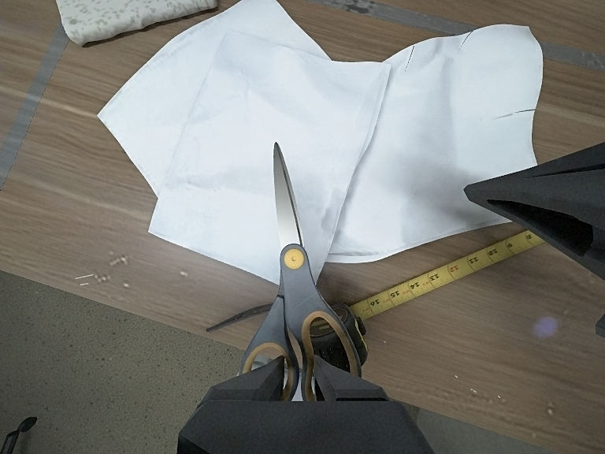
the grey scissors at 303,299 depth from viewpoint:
12 cm
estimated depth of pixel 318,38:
24 cm
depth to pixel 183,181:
23 cm
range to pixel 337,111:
22 cm
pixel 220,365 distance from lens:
102 cm
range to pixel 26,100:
24 cm
